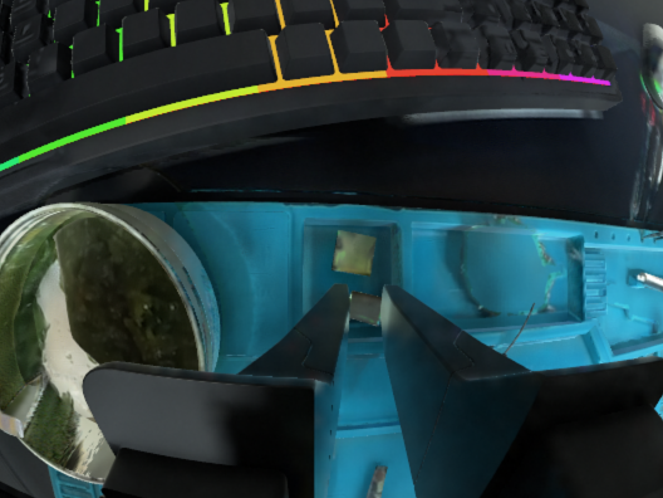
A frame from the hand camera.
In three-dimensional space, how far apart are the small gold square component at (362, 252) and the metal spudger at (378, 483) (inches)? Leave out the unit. 4
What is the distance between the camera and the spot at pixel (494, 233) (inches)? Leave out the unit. 6
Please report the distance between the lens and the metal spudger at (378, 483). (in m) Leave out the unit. 0.12
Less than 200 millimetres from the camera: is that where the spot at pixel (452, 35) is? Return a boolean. True
